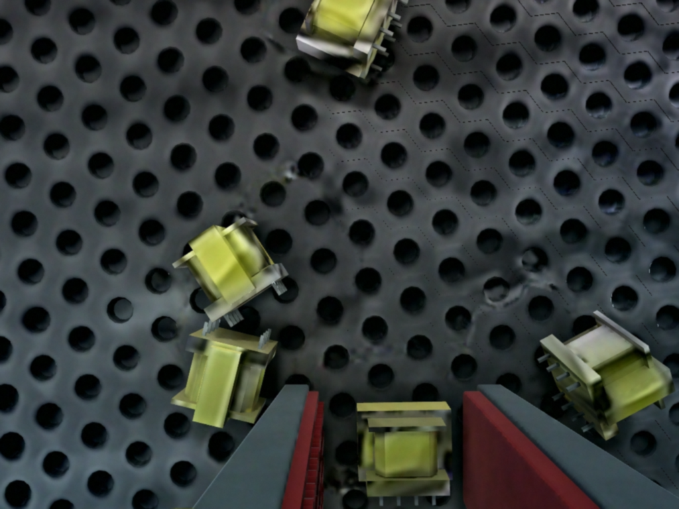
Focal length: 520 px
Question: Sideways and up-down adjustment to point the claw at the point at (x=463, y=71)? Answer in a sentence.
Answer: 0.6 inches right and 2.9 inches up should do it.

Question: To get my fingers lined up with the point at (x=117, y=262), which way and how far do I move sideways? Tell me briefly.
Answer: 2.2 inches left.

Question: What's the distance from the claw tips to the point at (x=374, y=109)? Answer in a sentence.
Answer: It's 2.7 inches.

Question: how far ahead of the gripper tips is the point at (x=463, y=71) along its axis
Tell me briefly.
Answer: 0.4 inches in the pointing direction.

Question: How far back from the lens is the point at (x=117, y=262)? Answer in a sentence.
Answer: Its depth is about 4.3 inches.

